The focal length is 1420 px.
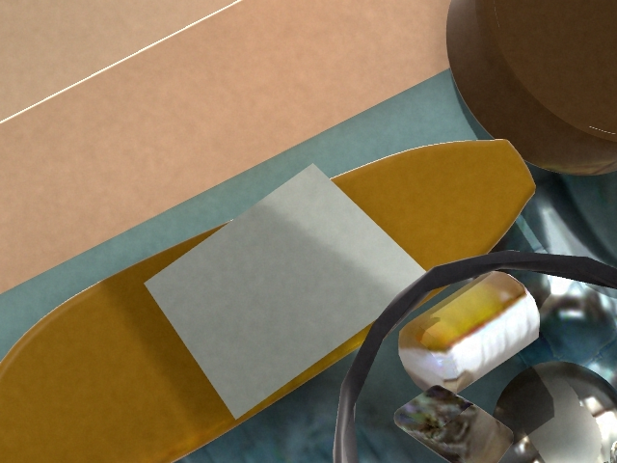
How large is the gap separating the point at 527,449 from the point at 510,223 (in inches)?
3.54

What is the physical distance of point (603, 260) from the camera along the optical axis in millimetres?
606

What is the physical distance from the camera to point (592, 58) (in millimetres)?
577

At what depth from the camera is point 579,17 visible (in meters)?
0.581

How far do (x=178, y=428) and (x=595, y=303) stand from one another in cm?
20.1

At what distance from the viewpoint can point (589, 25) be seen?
582 mm

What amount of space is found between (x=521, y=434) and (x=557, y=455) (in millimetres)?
18

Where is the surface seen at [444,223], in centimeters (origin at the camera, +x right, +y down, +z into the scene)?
(5.3, -0.3, 54.9)

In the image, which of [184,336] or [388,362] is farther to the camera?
[388,362]

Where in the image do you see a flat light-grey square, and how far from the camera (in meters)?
(265, 314), 0.503 meters

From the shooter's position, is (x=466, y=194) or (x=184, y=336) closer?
(x=184, y=336)

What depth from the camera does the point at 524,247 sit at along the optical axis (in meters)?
0.596

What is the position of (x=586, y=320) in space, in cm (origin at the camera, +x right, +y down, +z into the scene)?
(11.6, 3.7, 59.4)

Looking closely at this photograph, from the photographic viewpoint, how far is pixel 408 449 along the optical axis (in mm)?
552

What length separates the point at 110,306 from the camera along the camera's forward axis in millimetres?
496

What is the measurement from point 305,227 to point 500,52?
0.369 ft

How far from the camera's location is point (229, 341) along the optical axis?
1.626 ft

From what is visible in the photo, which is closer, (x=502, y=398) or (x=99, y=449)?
(x=99, y=449)
